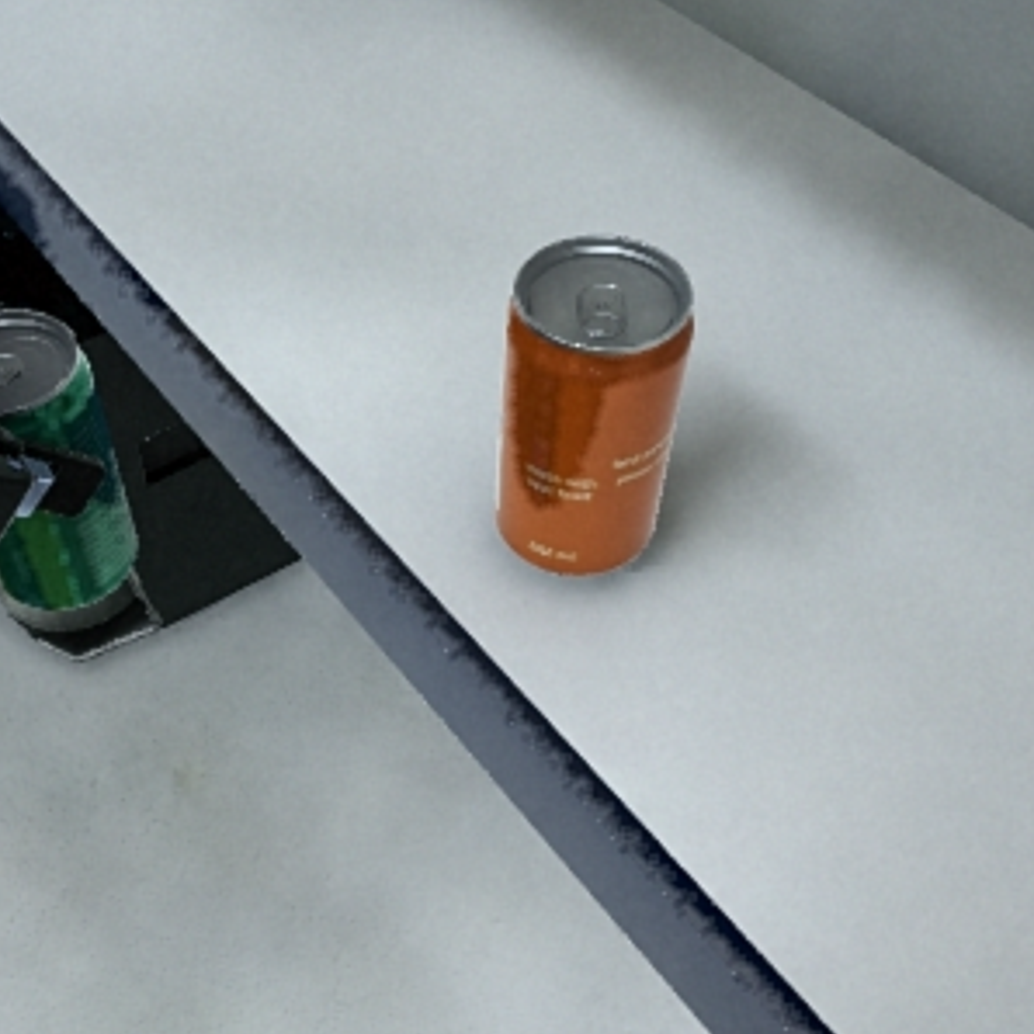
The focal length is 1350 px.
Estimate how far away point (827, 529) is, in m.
0.48
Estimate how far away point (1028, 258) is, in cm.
56.7
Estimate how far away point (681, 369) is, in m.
0.41
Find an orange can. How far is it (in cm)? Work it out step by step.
Location: (553, 466)
Edge pixels: (584, 575), (603, 236)
Span in the image = sqrt((603 - 584)**2 + (575 - 236)**2) = 340 px
Actual span ~ 11.2 cm
Depth = focal length * actual span / span in the image = 1350 * 11.2 / 340 = 44.5 cm
